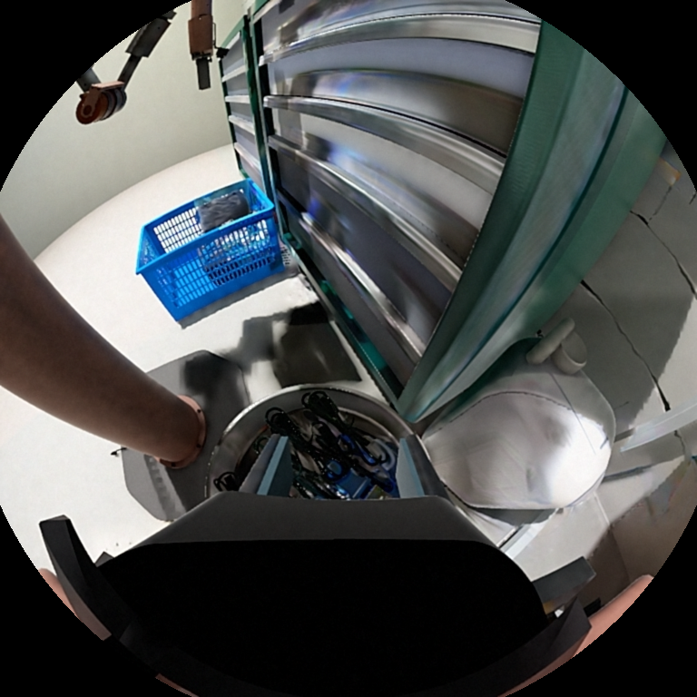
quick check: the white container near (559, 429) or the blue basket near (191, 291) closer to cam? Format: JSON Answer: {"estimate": "white container"}
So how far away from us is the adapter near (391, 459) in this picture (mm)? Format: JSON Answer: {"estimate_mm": 289}
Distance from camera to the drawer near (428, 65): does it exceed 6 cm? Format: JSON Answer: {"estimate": true}
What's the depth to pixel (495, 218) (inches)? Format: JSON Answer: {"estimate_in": 5.8}
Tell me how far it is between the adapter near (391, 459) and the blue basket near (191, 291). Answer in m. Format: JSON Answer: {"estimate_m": 0.816}
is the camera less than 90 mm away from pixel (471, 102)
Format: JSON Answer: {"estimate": false}
